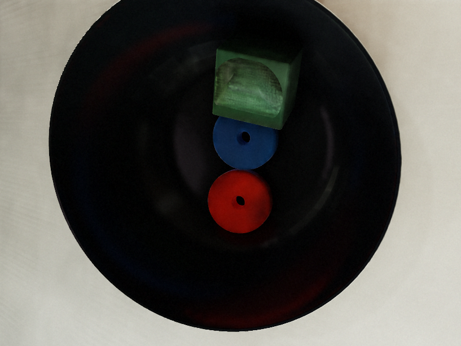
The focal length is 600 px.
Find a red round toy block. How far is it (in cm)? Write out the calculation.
Pixel: (255, 218)
Opposite edges: (217, 223), (263, 177)
Size in the image = sqrt((263 - 217)**2 + (223 - 177)**2) = 65 px
Real size ~ 3.7 cm
Distance from the camera = focal length * real size / size in the image = 600 * 3.7 / 65 = 34.2 cm
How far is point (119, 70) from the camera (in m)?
0.321
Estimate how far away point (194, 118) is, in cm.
34.9
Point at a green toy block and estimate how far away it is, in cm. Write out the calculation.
Pixel: (245, 69)
Opposite edges: (246, 121), (264, 36)
Size in the image = sqrt((264 - 246)**2 + (121 - 36)**2) = 87 px
Real size ~ 4.6 cm
Distance from the camera = focal length * real size / size in the image = 600 * 4.6 / 87 = 31.7 cm
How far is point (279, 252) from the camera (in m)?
0.343
